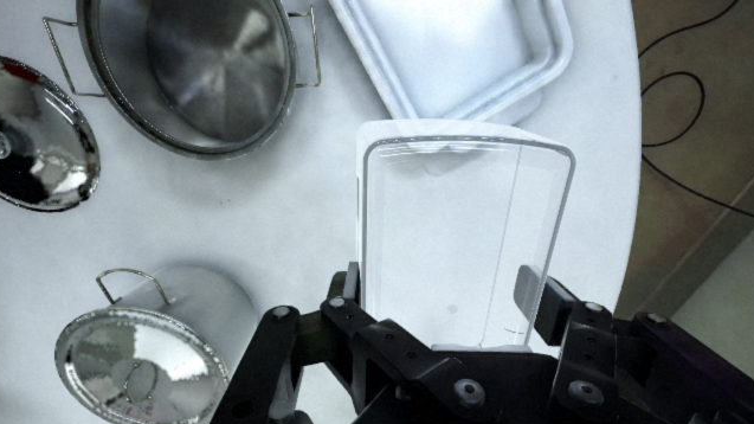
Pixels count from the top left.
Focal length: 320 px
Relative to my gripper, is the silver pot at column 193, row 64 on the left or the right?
Left, I think.
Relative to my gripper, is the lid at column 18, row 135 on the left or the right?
Left, I think.
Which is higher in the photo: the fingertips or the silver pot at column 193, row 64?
The silver pot at column 193, row 64 is higher in the photo.
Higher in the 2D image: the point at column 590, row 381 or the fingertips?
The fingertips are higher in the 2D image.
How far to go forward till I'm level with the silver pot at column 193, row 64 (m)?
The silver pot at column 193, row 64 is 0.065m ahead.
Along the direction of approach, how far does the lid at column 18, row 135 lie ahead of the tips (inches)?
That'd be 2.2in.
